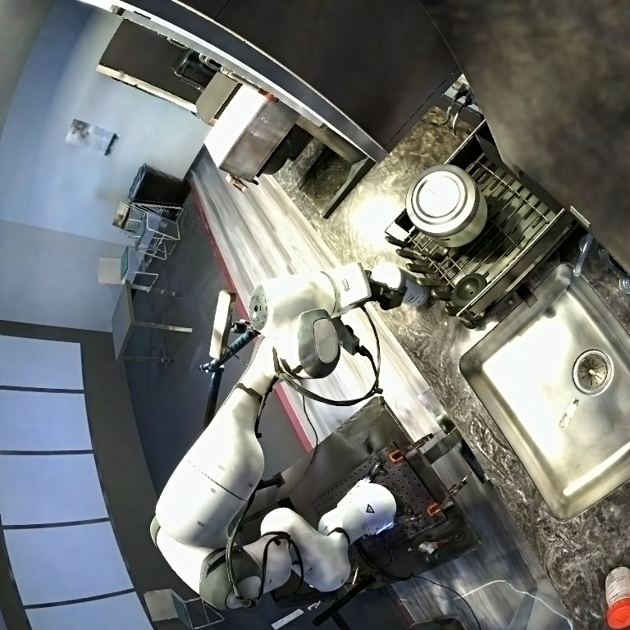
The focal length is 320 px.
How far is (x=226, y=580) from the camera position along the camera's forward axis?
0.32 m

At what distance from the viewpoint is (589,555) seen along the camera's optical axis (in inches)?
16.52

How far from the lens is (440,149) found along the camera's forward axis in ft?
2.72

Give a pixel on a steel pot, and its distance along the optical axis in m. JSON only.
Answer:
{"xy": [444, 189], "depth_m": 0.585}

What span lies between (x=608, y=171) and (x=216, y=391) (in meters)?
1.03

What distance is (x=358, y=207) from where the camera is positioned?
101.2 cm

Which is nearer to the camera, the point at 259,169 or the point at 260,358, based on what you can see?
the point at 260,358

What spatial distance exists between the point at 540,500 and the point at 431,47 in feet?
2.98

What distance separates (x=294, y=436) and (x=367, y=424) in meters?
1.35

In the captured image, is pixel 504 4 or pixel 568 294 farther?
pixel 568 294

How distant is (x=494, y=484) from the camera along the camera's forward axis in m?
0.64

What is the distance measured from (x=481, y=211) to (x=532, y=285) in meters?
0.24

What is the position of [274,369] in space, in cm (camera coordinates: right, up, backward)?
(-7.1, -9.5, -55.8)

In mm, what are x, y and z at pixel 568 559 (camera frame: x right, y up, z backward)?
(621, -597, -453)

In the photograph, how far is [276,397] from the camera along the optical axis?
237.4 centimetres

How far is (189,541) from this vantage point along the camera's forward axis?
13.04 inches

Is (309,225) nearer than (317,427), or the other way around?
(317,427)

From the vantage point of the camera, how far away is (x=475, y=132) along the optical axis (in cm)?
58.7
